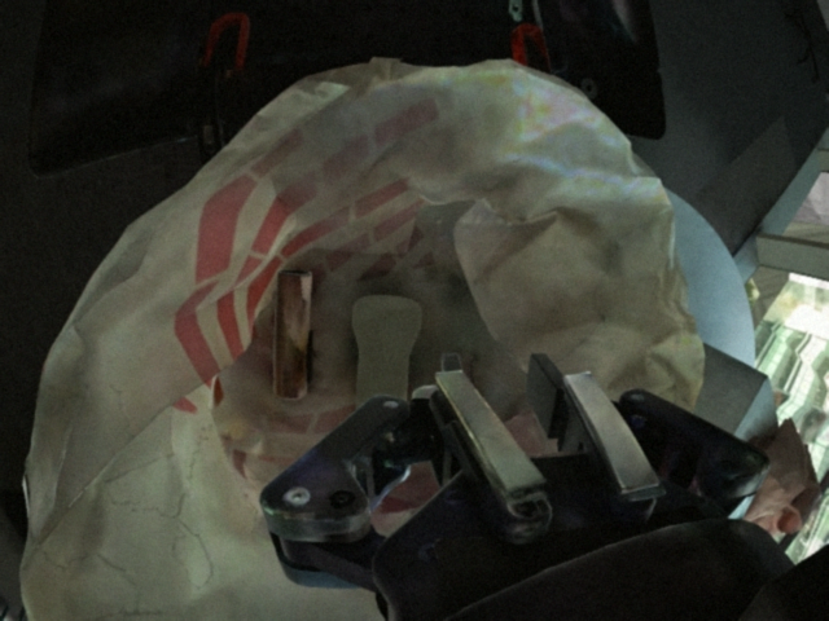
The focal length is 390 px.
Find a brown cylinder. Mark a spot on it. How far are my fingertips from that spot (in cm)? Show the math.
Where the fingertips would meet: at (492, 373), depth ~ 17.0 cm
Brown cylinder: at (289, 344), depth ~ 25.6 cm
Forward = object depth - fingertip depth = 25.6 - 17.0 = 8.6 cm
Right of the fingertips ~ -12.0 cm
Down from the fingertips ~ -0.5 cm
Distance = sqrt(forward**2 + right**2 + down**2) = sqrt(8.6**2 + (-12.0)**2 + (-0.5)**2) = 14.8 cm
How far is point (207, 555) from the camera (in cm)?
11.0
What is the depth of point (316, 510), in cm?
7.1
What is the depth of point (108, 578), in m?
0.07
